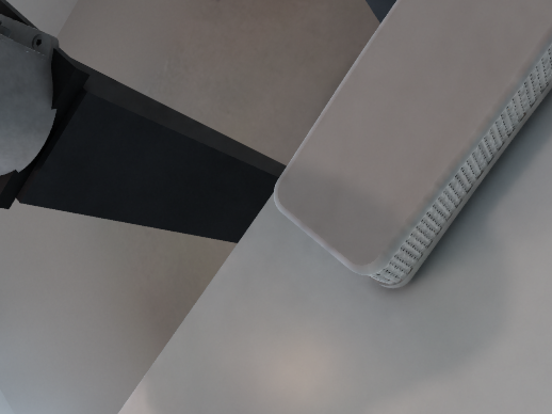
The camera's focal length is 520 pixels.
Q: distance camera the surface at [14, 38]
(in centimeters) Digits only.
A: 57.2
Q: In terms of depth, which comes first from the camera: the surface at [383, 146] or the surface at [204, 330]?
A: surface at [383, 146]
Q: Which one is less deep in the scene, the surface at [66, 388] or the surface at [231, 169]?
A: surface at [231, 169]
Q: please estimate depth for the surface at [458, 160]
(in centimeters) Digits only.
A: 28.2
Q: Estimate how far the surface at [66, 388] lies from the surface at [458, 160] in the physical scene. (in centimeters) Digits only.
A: 152.4
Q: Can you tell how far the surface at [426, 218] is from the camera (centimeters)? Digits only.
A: 30.0
